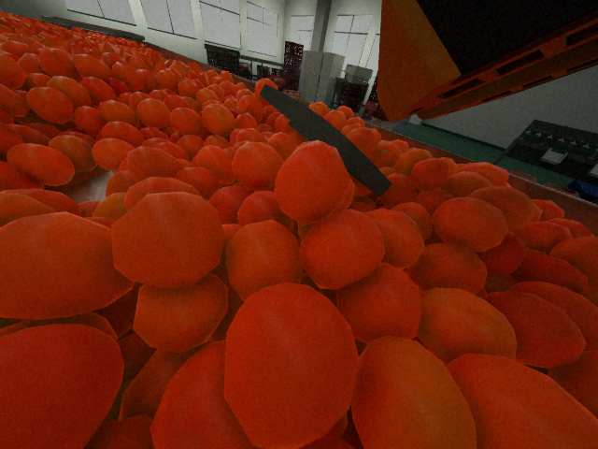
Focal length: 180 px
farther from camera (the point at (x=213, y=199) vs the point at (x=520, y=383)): The point at (x=213, y=199)
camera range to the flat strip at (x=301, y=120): 125 mm
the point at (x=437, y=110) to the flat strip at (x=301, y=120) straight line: 80 mm
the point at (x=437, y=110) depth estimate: 91 mm
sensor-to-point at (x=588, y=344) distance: 69 mm
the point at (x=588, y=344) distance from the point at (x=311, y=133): 163 mm
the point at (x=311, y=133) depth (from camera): 124 mm
